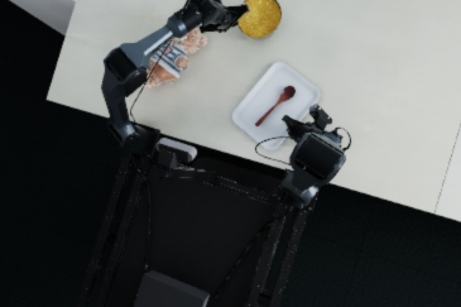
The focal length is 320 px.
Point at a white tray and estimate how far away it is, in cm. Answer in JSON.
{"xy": [259, 105], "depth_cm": 112.1}
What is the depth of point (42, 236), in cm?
211.4
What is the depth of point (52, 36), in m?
2.198
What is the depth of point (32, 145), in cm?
217.4
